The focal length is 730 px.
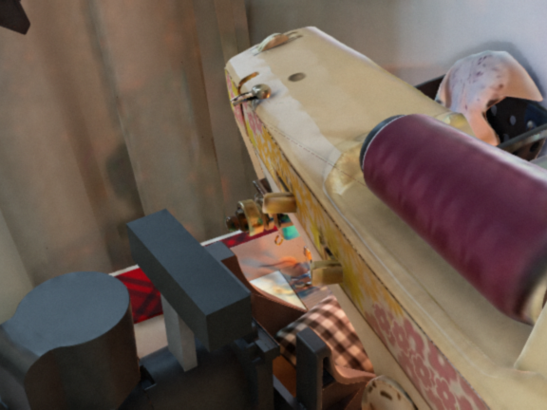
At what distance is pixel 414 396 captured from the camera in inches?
12.92

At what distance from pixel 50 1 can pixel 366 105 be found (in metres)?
0.844

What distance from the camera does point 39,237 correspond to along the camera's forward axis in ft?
4.109

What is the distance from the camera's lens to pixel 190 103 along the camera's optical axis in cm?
130.9

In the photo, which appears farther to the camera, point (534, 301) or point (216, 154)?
point (216, 154)

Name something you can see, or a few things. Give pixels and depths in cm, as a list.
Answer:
- maroon thread cone (517, 204): 26.6 cm

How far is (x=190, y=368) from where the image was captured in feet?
1.354

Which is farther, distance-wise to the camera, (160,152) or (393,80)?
(160,152)

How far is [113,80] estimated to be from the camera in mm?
1150

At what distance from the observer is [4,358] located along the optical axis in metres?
0.339

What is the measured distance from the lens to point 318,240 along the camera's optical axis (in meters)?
0.386

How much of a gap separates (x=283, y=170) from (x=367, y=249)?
0.102 meters

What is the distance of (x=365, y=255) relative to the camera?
326 millimetres

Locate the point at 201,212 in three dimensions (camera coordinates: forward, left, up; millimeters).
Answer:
(1402, 137, -14)

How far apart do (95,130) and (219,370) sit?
0.923 m

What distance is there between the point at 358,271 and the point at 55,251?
3.354 feet

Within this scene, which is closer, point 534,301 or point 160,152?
point 534,301

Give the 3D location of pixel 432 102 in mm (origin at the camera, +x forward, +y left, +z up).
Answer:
(409, -88, 57)
